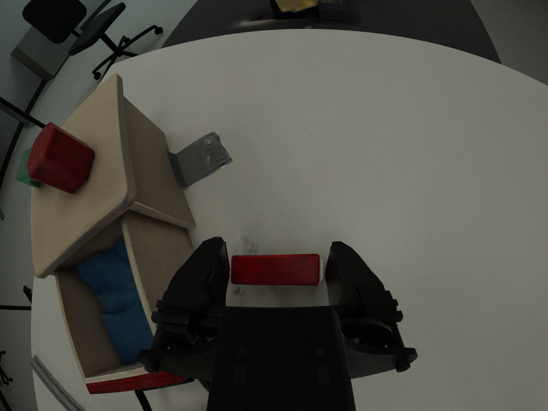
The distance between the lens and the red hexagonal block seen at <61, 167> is 11.8 centimetres.
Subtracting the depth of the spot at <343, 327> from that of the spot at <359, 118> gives 15.4 centimetres.
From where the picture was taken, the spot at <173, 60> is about 31.5 centimetres away.
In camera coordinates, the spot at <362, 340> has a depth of 7.5 centimetres.
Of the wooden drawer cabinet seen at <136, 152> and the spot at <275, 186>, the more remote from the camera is the spot at <275, 186>.
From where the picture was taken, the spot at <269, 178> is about 22.5 centimetres away.
